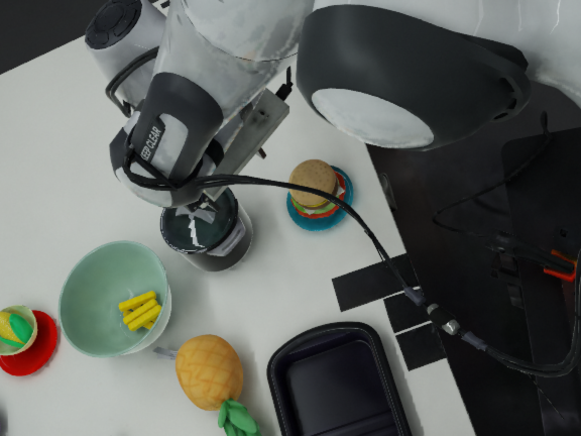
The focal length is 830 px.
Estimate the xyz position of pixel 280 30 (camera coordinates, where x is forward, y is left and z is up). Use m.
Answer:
(0.514, 0.006, 0.116)

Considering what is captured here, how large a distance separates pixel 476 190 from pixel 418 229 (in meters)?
0.165

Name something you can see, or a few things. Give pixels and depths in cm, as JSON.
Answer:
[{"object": "colourful toy food", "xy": [16, 332], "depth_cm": 119.6}, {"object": "black saucepan", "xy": [226, 247], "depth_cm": 110.6}, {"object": "green bowl", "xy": [88, 279], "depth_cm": 117.3}, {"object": "yellow potato fry", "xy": [123, 307], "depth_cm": 117.2}, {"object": "orange pineapple", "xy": [208, 368], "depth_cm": 104.2}]

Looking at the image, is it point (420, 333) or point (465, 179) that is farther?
point (465, 179)

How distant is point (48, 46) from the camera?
260.7 cm

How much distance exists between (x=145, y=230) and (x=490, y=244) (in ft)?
1.720

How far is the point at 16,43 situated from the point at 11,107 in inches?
52.38

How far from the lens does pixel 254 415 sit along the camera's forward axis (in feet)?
3.547

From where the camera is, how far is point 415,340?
1.058m

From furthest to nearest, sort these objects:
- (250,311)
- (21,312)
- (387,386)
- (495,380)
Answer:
1. (495,380)
2. (21,312)
3. (250,311)
4. (387,386)

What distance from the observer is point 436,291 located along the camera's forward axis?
1.898 meters

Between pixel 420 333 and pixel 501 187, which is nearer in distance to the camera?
pixel 420 333

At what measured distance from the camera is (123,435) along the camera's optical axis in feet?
3.691

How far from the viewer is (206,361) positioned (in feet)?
3.431

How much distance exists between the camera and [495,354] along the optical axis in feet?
2.485

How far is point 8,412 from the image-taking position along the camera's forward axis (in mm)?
1195

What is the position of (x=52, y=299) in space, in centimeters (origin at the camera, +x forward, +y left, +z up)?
(125.2, 36.4, -12.5)

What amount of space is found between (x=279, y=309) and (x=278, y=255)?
7.9cm
